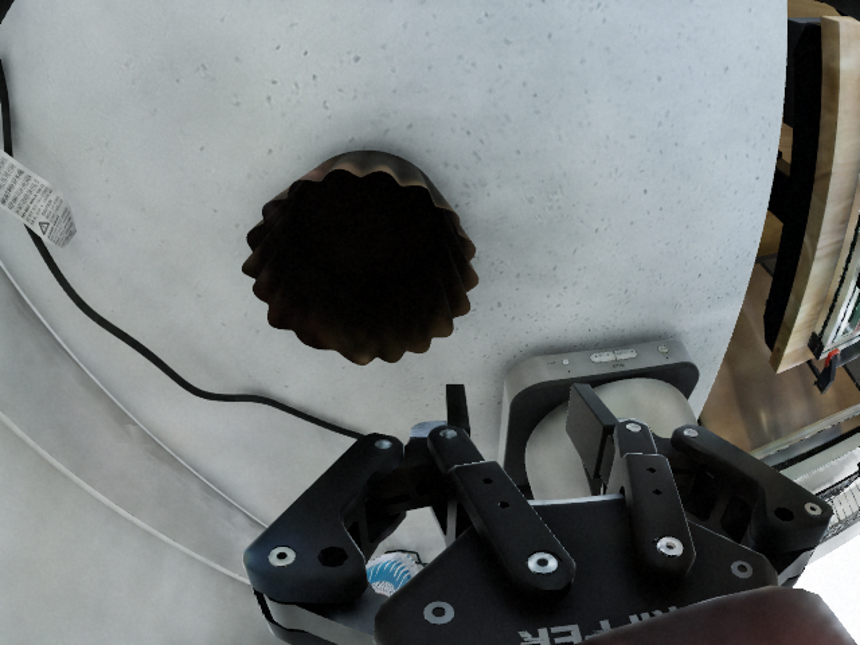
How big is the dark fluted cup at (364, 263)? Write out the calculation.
Actual size ≈ 12.5 cm
Opposite edges: (272, 327), (449, 205)
Size in pixels = sqrt((449 - 272)^2 + (327 - 205)^2) = 215 px
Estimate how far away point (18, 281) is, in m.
0.256
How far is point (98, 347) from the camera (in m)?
0.315
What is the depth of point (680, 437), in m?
0.110
